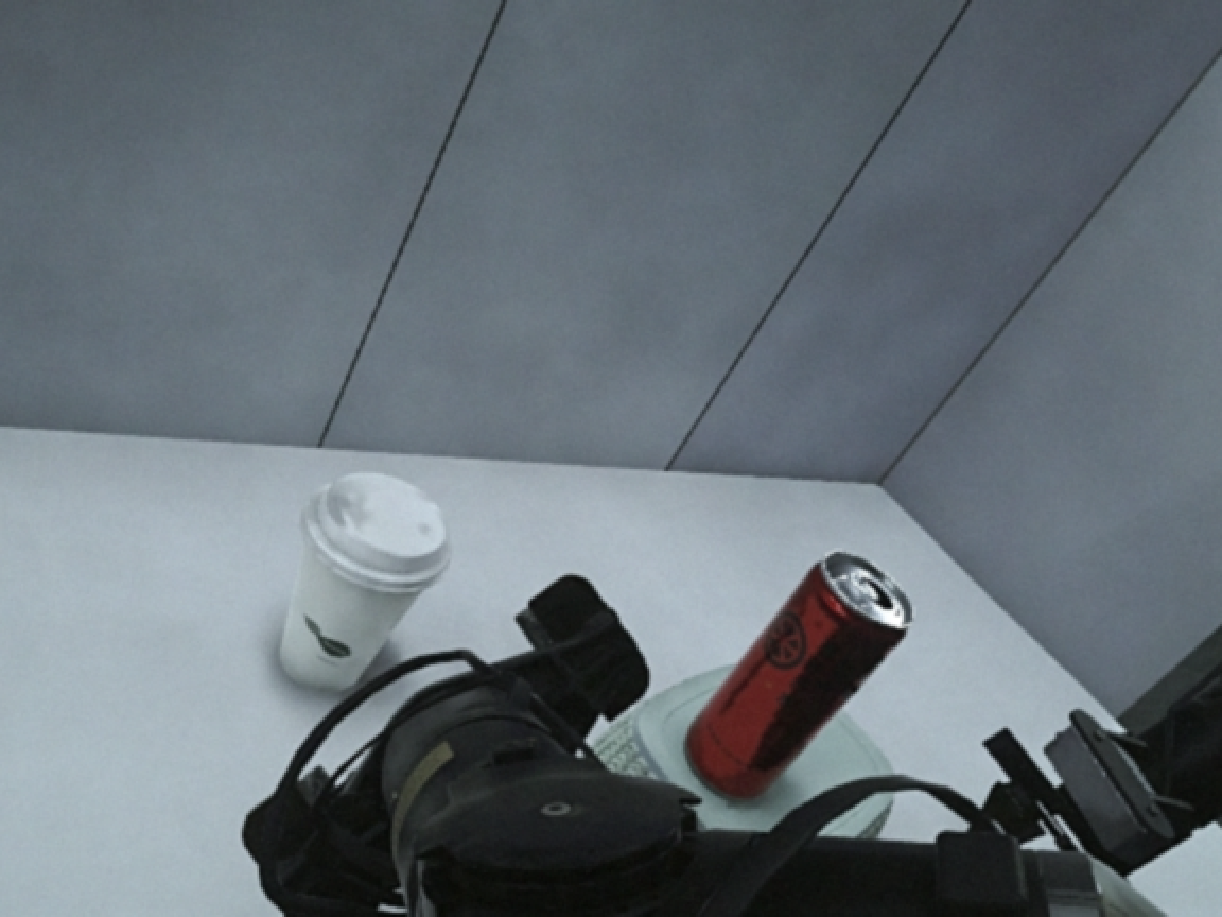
I'm curious how wide the red drink can is.
approx. 6 cm
In the real world, how long is the red drink can?
approx. 15 cm
Along its longest axis, how long is the white cup?
approx. 14 cm
What distance is the red drink can from the camera at?
approx. 50 cm
